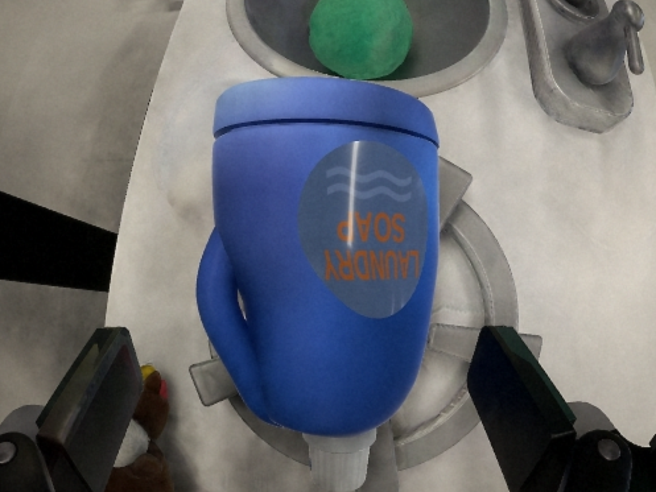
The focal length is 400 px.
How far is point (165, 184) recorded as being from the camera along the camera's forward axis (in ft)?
0.597

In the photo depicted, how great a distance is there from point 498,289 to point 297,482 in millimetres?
121

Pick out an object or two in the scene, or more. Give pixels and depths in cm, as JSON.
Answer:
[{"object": "blue bottle", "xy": [305, 276], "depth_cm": 9.9}, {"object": "toy tap knob", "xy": [598, 65], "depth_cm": 14.5}]

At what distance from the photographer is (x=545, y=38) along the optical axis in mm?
165

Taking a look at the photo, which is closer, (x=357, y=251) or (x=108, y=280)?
(x=357, y=251)

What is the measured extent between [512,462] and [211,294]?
85 mm

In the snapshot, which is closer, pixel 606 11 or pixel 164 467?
pixel 164 467

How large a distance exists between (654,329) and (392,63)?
209 mm

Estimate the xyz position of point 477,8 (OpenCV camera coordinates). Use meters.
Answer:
(0.096, -0.149, 0.208)

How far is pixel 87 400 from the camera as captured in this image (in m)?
0.062

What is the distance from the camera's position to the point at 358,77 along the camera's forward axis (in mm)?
230

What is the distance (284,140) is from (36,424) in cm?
8.3

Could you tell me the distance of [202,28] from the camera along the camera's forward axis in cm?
19.8

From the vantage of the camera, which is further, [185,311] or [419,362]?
[185,311]

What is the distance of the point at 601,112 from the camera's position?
0.158m

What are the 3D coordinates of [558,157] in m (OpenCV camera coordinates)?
(0.116, -0.045, 0.174)

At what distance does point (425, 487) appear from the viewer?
0.498 feet

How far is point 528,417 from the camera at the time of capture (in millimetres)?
65
